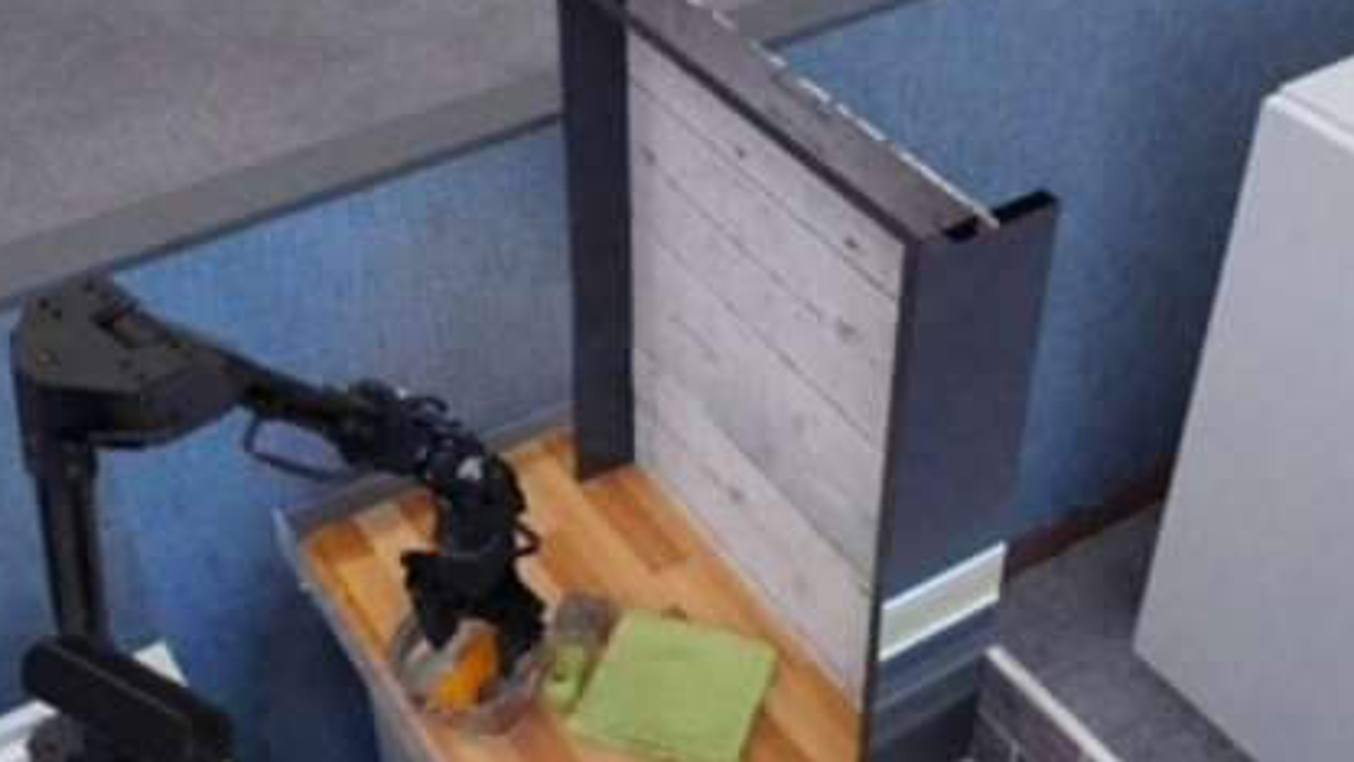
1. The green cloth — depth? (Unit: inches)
About 43.7 inches.
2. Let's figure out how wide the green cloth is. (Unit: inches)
About 4.2 inches.
